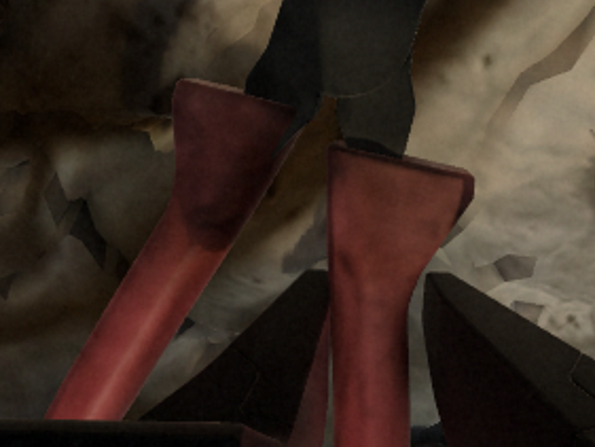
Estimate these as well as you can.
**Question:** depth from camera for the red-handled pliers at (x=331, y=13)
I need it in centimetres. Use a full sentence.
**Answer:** The distance from the camera to the red-handled pliers at (x=331, y=13) is 9.1 centimetres.

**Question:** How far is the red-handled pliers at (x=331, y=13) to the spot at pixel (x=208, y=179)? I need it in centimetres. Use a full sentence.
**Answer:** The Euclidean distance from the red-handled pliers at (x=331, y=13) to the spot at pixel (x=208, y=179) measures 3.1 centimetres.

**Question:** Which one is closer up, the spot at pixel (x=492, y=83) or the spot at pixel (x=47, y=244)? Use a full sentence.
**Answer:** Of the spot at pixel (x=492, y=83) and the spot at pixel (x=47, y=244), the camera is closer to the spot at pixel (x=492, y=83).

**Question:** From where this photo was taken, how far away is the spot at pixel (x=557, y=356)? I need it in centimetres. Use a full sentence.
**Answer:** Looking through the camera, the spot at pixel (x=557, y=356) is about 7.7 centimetres away.

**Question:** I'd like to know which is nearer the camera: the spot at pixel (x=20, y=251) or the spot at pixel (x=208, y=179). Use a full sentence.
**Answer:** Measured from the camera, the closer of the spot at pixel (x=20, y=251) and the spot at pixel (x=208, y=179) is the spot at pixel (x=208, y=179).

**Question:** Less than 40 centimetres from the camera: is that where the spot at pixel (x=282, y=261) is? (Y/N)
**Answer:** Y

